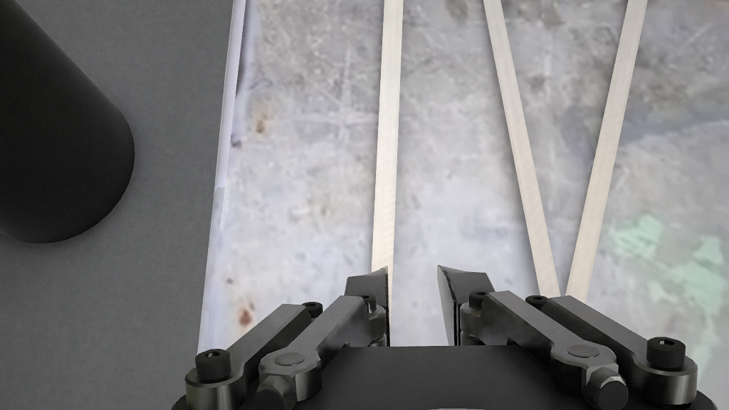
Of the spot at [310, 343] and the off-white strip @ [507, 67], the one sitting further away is the off-white strip @ [507, 67].
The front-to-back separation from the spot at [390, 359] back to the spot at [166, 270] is 14.5in.
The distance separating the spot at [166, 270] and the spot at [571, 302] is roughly 16.0in.
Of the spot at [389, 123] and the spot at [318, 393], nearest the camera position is the spot at [318, 393].
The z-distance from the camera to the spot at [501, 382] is 4.9in.
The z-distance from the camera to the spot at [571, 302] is 5.7in.
